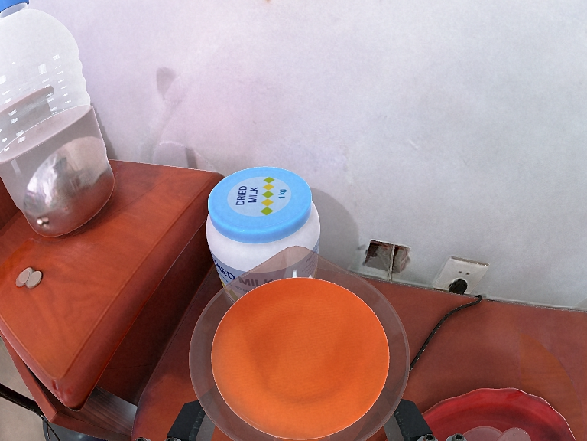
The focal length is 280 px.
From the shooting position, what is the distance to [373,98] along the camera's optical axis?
0.313m

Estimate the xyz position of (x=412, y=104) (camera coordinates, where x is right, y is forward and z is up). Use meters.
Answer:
(0.147, 0.300, 0.143)

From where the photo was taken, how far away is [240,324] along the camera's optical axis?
5.12 inches

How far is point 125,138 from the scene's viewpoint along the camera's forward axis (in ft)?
1.586

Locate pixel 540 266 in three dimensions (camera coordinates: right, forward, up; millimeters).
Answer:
(463, 368, -85)

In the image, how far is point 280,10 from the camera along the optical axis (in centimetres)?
27.0

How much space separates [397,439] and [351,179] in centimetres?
34.7

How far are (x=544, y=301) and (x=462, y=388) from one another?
0.358 metres

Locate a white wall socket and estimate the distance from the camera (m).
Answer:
(464, 279), 0.438 m

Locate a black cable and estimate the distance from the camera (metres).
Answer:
(416, 358), 0.308 metres

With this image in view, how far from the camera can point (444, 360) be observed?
0.306 meters

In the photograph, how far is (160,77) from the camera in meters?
0.375

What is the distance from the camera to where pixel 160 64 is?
1.176 ft

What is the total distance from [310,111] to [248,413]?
34.3 centimetres

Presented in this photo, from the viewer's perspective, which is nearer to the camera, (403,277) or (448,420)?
(448,420)

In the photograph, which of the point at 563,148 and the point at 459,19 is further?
the point at 563,148

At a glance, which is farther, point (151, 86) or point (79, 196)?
point (151, 86)

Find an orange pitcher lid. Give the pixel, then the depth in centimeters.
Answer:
(312, 351), 12.1 centimeters

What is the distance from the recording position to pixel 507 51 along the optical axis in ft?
0.692

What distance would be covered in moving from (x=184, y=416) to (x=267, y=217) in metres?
0.202
